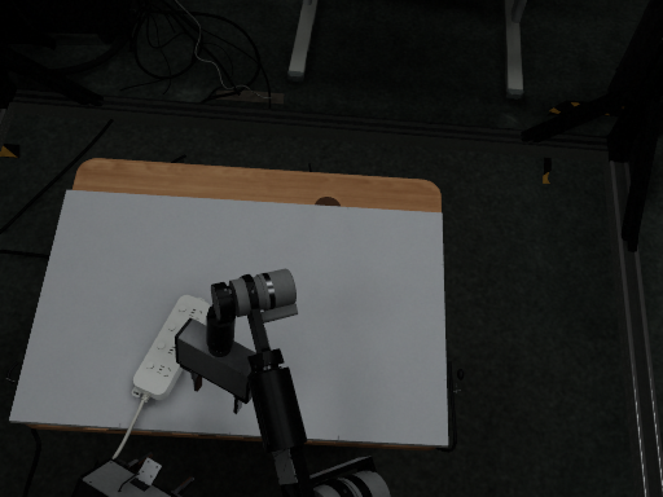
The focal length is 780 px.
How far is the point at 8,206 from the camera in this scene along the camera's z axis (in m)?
2.387

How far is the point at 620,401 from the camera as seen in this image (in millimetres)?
2161

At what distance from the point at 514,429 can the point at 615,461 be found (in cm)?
27.6

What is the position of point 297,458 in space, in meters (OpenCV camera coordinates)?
(-0.048, 0.295, 1.088)

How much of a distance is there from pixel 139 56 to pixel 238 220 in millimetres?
1329

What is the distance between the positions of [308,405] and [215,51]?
167.3 cm

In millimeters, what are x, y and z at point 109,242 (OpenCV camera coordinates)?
(-457, -12, 1598)

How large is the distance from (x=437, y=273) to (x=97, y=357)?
0.689m

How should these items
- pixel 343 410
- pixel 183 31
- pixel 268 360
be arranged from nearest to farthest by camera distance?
pixel 268 360
pixel 343 410
pixel 183 31

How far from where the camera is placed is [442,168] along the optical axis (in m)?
2.533

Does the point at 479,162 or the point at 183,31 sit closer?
the point at 479,162

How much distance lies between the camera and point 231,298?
1.119 m

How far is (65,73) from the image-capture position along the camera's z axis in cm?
264.0

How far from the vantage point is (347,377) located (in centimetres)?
147.7

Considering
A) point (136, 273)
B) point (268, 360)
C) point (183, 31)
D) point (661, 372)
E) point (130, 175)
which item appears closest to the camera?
point (268, 360)

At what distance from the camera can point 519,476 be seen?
6.706 feet

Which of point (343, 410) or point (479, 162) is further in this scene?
point (479, 162)

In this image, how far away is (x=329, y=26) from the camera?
2830 mm

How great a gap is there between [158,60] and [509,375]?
5.215ft

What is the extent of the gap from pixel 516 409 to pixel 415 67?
4.136 ft

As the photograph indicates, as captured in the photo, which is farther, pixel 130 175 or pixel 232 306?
pixel 130 175

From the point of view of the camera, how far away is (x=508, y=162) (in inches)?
100.71

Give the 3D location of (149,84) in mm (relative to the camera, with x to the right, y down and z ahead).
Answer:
(-621, -559, 2654)
